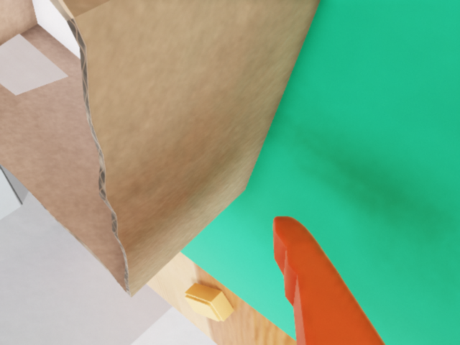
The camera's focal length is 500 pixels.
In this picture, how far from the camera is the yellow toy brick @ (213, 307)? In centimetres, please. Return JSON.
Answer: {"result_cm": 28.9}
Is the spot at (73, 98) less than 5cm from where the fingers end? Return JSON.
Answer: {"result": false}
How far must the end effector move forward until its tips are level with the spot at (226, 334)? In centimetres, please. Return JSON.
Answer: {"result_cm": 8.4}
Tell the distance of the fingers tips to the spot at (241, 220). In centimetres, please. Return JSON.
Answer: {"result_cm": 7.1}
